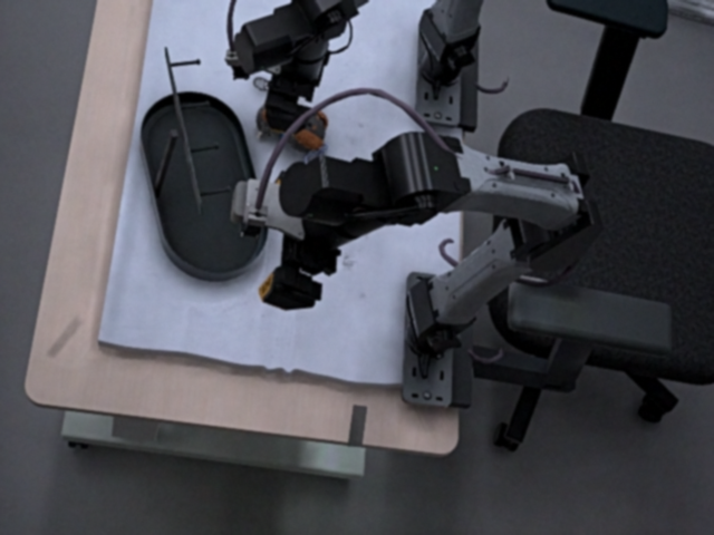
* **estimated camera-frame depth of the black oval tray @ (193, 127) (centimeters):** 180
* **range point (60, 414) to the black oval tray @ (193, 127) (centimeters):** 71
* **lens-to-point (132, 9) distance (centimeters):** 189
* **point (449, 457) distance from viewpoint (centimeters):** 236
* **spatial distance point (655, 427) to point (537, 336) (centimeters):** 60
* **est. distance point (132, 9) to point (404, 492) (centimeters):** 103
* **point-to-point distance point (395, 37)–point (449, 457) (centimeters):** 85
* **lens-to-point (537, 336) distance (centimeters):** 202
